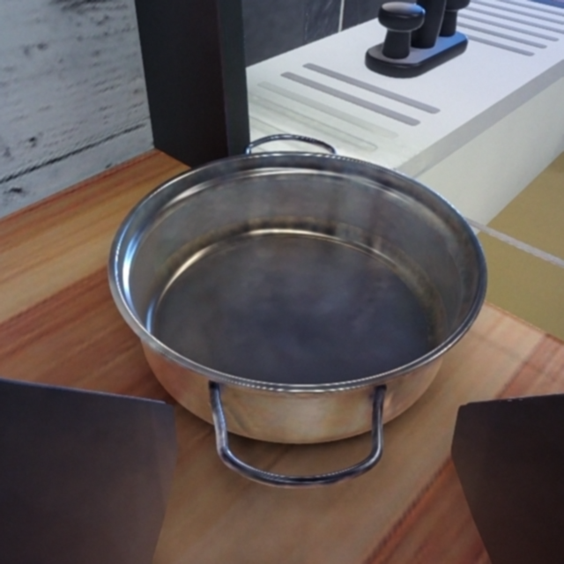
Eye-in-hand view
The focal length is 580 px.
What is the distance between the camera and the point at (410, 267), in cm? 18.4 centimetres.
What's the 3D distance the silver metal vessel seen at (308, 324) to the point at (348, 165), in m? 0.054 metres.
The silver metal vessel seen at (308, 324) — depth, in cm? 16.8 centimetres.
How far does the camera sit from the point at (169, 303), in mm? 173 millimetres.
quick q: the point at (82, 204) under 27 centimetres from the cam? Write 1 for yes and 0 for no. 1
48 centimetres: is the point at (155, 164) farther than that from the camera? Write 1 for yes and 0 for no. 0
